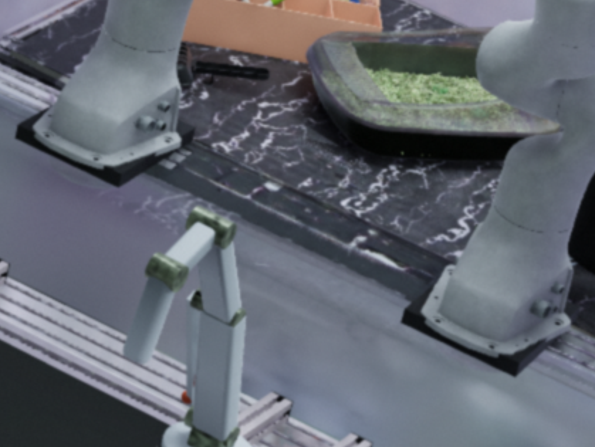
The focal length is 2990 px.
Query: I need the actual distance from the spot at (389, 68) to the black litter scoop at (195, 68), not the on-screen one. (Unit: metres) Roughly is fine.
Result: 0.3
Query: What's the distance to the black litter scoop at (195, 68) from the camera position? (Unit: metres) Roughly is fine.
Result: 4.4
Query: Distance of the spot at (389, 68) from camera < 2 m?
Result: no
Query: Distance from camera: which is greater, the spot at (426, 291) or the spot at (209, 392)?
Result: spot at (426, 291)
